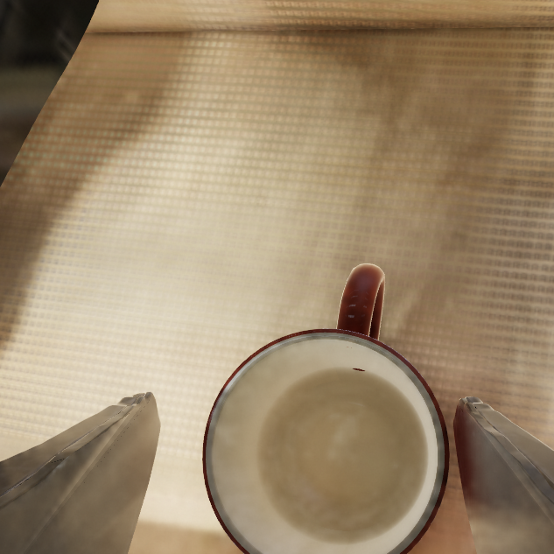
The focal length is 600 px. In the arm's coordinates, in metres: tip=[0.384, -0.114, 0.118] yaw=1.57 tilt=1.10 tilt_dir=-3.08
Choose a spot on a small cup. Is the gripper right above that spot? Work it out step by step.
Small cup: pixel (315, 488)
Going straight down, the gripper lands at: (339, 415)
Offset right in the image ≈ -0.008 m
Offset up in the image ≈ -0.023 m
Image right, in the arm's axes = (cos(yaw), sin(yaw)) = (cos(1.57), sin(1.57)) = (0.001, 1.000)
Image up, in the arm's axes = (-sin(yaw), cos(yaw)) = (-1.000, 0.001)
Move = offset right × image right + offset up × image up = -0.008 × (0.001, 1.000) + (-0.023) × (-1.000, 0.001) = (0.023, -0.008) m
Goal = tip + move = (0.384, -0.114) + (0.023, -0.008) = (0.407, -0.122) m
Distance to move = √(0.023² + (-0.008)²) = 0.024 m
Lined up (within 0.02 m)? 0.024 ≥ 0.02, so no
